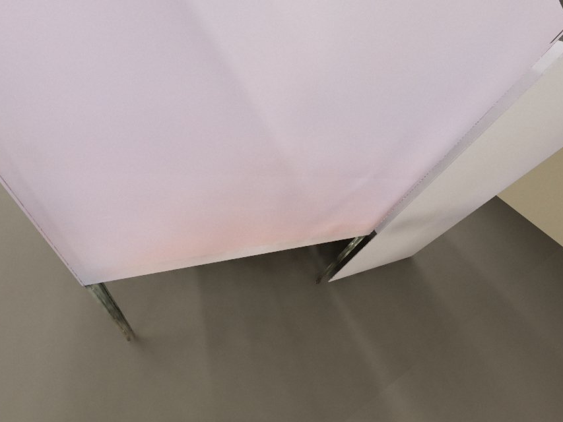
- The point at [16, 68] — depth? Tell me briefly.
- 29.0 centimetres, roughly.
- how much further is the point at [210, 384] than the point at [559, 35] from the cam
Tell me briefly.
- About 57.4 centimetres.
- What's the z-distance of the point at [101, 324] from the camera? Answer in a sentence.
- The camera is 115.7 centimetres from the point at [101, 324].
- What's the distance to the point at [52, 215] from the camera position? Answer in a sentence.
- That's 45.9 centimetres.
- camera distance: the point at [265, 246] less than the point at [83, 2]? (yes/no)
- No
